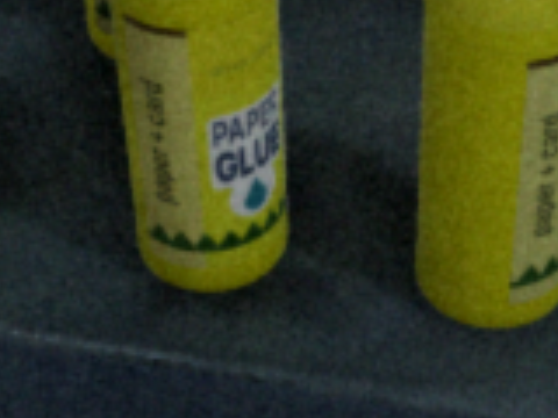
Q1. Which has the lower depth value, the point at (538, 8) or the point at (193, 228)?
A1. The point at (538, 8) is nearer.

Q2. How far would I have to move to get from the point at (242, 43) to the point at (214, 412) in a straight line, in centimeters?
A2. I'd say 8.4 cm.

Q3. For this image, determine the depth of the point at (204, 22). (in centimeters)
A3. Estimated at 33.1 cm.

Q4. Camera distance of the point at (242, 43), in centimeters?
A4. Estimated at 33.8 cm.

